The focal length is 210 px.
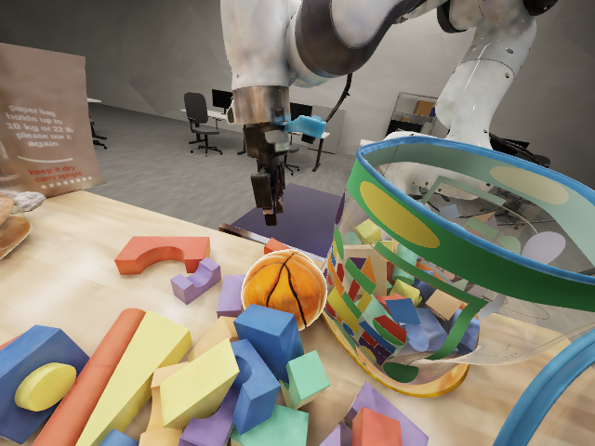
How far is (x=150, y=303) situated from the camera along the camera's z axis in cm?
36.1

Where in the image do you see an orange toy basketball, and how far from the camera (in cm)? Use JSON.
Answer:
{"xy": [304, 287], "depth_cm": 30.6}

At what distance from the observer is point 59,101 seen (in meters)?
0.553

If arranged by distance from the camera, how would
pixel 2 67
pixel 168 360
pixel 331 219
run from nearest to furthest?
pixel 168 360 → pixel 2 67 → pixel 331 219

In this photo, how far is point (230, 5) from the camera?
0.876 ft

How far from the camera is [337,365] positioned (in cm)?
31.6

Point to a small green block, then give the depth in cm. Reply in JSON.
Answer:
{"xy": [306, 384], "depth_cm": 22.5}

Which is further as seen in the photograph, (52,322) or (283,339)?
(52,322)

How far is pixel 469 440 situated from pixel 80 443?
1.376ft

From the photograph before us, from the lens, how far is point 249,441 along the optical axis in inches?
8.27

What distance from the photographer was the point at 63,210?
546 millimetres

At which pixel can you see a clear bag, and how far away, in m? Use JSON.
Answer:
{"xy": [435, 238], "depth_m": 0.179}

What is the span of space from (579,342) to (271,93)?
37.5 centimetres

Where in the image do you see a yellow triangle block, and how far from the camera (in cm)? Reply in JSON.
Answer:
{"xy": [143, 356], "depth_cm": 26.0}

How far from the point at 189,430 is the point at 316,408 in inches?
6.00

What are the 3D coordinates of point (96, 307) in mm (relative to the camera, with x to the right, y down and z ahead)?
(-323, 135, 343)

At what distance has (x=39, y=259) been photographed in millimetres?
406

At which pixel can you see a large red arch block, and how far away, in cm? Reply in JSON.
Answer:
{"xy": [132, 258], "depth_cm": 39.0}

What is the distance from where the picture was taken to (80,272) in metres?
0.394

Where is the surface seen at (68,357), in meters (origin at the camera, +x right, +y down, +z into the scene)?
(-0.259, 0.152, 0.242)

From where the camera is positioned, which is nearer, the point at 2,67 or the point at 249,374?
the point at 249,374

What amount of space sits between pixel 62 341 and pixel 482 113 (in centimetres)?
73.2
